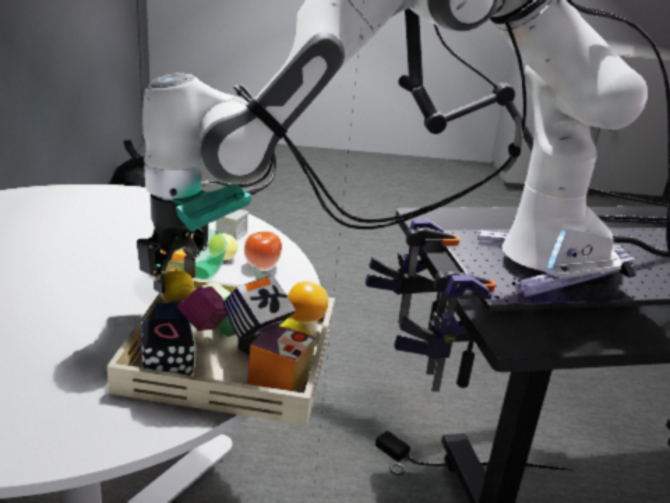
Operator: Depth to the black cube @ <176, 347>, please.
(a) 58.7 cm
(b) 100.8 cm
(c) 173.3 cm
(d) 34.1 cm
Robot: (b)
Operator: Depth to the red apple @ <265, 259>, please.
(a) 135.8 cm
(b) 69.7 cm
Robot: (a)
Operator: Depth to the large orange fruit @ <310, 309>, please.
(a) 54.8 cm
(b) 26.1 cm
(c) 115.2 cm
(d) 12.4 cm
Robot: (c)
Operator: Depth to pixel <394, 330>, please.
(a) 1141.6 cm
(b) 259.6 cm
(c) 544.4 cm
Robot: (b)
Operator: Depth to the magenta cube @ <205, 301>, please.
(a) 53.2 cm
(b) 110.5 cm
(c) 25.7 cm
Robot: (b)
